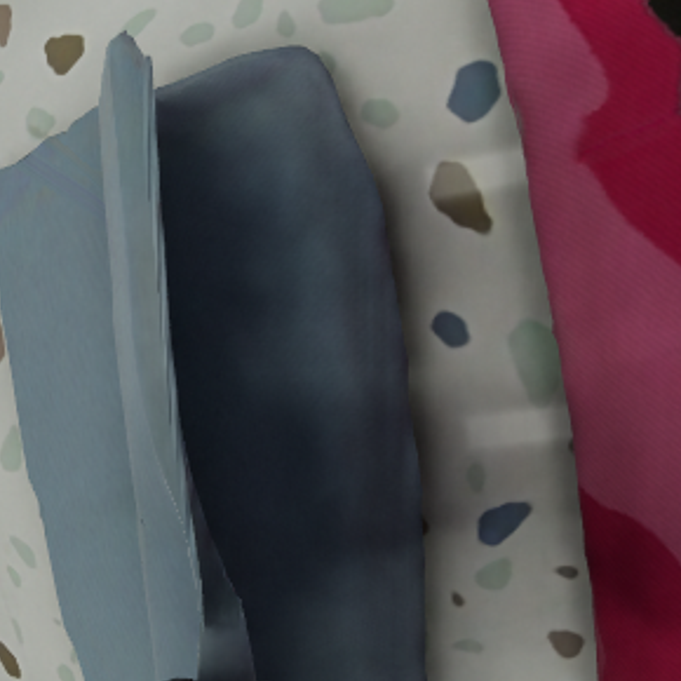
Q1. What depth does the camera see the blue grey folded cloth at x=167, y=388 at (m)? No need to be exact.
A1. 0.10 m.

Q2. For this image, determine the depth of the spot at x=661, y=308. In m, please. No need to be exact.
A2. 0.10 m.

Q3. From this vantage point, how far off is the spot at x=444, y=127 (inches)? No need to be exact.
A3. 6 in.

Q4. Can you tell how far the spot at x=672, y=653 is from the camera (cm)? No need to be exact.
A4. 10 cm.

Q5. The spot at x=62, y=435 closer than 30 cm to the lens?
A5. Yes.

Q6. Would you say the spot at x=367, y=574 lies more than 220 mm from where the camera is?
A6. No.

